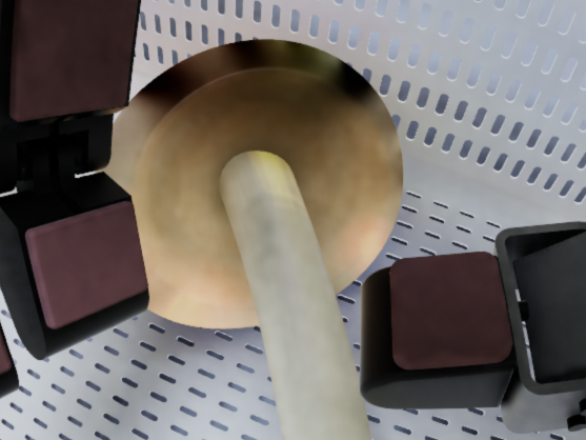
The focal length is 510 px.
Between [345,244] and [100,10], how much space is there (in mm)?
125

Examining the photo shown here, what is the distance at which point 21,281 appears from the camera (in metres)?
0.08

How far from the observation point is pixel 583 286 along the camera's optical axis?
3.28 inches

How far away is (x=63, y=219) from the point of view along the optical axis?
0.282 feet

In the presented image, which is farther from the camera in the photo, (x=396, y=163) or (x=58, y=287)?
(x=396, y=163)

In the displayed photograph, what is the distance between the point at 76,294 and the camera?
0.09 meters

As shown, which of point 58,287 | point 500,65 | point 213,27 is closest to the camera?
point 58,287

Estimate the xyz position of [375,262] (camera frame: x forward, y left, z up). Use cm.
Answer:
(19.6, -3.2, -1.6)

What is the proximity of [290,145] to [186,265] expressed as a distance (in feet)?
0.17

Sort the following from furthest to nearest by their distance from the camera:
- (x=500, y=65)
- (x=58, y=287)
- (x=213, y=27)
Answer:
1. (x=213, y=27)
2. (x=500, y=65)
3. (x=58, y=287)

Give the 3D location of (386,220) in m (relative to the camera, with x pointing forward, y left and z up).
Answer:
(0.176, -0.032, 0.000)

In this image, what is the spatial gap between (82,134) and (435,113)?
13.9 centimetres

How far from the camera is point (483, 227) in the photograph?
0.20m

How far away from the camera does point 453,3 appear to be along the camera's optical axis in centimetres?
15.6

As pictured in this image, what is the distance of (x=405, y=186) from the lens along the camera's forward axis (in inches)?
8.31

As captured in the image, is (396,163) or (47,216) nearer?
(47,216)

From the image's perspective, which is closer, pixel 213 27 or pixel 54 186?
pixel 54 186

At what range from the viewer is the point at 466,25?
0.27 meters

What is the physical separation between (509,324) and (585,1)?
0.12 m

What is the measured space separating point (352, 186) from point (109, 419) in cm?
12.2

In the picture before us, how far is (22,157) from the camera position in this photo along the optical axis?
86 millimetres

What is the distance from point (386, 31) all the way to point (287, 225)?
81 millimetres

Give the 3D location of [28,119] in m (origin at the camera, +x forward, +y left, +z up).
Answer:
(0.075, 0.043, 0.017)
